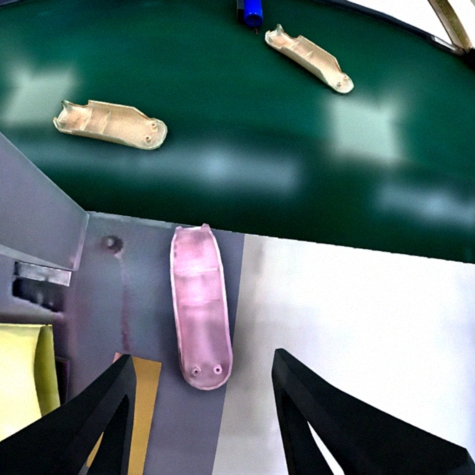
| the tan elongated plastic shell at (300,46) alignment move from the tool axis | 9.7 centimeters to the right / 16.4 centimeters up. |
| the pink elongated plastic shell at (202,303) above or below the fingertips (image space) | Above. |
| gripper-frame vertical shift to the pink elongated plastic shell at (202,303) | 1.7 centimeters down. |
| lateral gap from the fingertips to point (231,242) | 1.9 centimeters to the right. |
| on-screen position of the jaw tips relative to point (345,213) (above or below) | Below. |
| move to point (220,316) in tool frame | 1.2 centimeters to the right / 2.1 centimeters down / 5.9 centimeters forward. |
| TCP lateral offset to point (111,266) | 5.3 centimeters to the left. |
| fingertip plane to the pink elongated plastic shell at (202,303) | 6.6 centimeters. |
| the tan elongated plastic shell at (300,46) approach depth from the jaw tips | 20.4 centimeters. |
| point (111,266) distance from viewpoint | 17.8 centimeters. |
